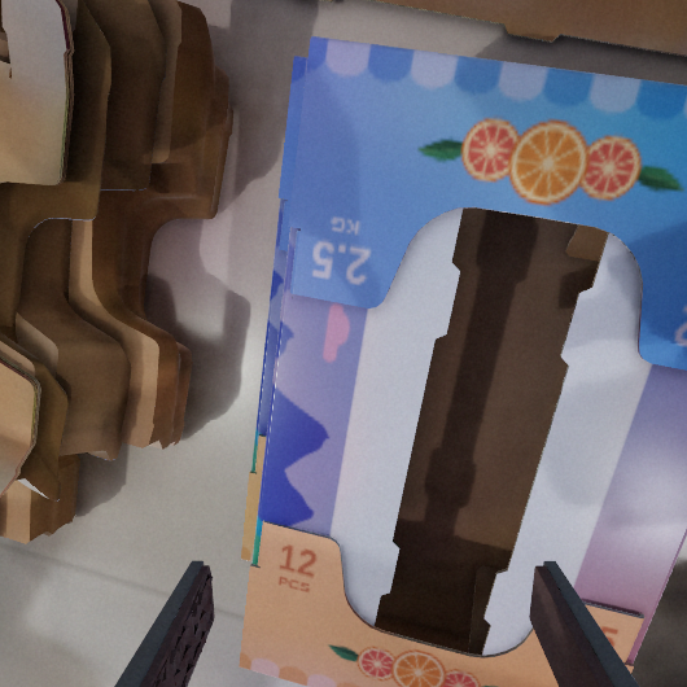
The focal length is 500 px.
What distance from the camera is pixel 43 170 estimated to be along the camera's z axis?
1.060ft

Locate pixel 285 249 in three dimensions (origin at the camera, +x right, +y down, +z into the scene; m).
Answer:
(-0.041, -0.067, 0.373)

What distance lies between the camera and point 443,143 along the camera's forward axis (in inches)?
9.95

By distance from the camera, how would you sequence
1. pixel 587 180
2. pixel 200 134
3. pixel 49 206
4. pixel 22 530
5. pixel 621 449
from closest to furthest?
pixel 587 180, pixel 621 449, pixel 49 206, pixel 200 134, pixel 22 530

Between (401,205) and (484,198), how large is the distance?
42 mm

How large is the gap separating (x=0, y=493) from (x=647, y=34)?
0.573 m

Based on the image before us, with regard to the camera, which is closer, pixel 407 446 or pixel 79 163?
pixel 407 446

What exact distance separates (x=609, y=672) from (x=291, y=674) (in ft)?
0.992

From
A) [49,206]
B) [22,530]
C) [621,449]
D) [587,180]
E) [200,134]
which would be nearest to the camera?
[587,180]

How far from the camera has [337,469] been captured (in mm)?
301

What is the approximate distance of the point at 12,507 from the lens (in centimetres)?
47.7

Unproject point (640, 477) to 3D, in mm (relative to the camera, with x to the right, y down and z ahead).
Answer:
(166, 75, 262)

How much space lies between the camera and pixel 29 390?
1.182 feet

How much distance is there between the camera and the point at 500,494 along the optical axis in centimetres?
37.1

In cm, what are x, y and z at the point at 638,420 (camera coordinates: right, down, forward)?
(15.9, 4.2, 25.7)

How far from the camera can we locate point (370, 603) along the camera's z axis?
1.028 feet

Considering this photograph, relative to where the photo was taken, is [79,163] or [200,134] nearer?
[79,163]

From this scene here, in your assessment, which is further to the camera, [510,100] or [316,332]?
[316,332]

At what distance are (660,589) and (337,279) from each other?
26.0cm

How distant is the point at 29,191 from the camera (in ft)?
1.156

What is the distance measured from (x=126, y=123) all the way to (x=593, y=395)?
342 mm

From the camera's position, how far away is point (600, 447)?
26.4 cm

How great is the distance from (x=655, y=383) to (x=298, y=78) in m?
0.293
